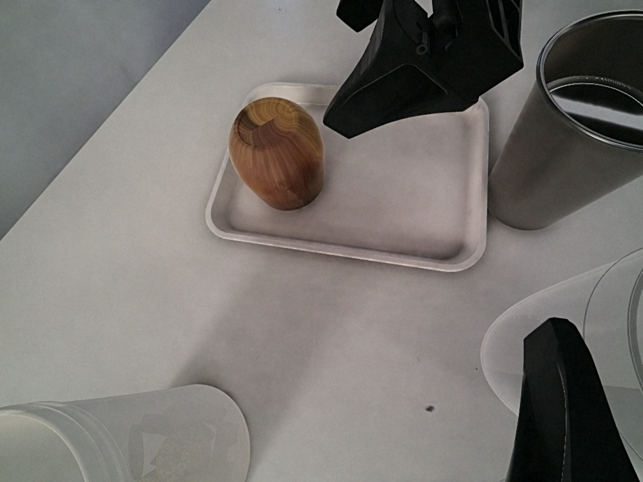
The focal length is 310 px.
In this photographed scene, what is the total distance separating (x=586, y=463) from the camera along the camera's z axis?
0.070 meters

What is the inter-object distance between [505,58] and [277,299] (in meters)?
0.218

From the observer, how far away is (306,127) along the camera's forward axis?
22.5 centimetres

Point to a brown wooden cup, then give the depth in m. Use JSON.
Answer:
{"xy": [260, 154], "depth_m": 0.217}

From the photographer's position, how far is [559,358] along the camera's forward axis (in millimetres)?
90

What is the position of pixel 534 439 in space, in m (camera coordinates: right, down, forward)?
(0.067, 0.062, 0.096)

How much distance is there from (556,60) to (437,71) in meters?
0.131

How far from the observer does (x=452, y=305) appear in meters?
0.240

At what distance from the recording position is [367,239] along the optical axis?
0.266 m

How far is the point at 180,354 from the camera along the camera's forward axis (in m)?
0.256

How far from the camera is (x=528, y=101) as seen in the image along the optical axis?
17.7 cm

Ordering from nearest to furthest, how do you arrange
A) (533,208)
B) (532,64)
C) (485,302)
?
(533,208) → (485,302) → (532,64)

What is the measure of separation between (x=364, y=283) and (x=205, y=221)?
0.164m

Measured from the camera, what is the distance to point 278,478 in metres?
0.216

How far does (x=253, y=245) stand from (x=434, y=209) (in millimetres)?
165

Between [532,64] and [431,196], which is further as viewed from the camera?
[532,64]

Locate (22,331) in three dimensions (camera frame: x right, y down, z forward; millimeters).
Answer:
(-277, 83, 285)

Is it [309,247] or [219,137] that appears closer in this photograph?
[309,247]
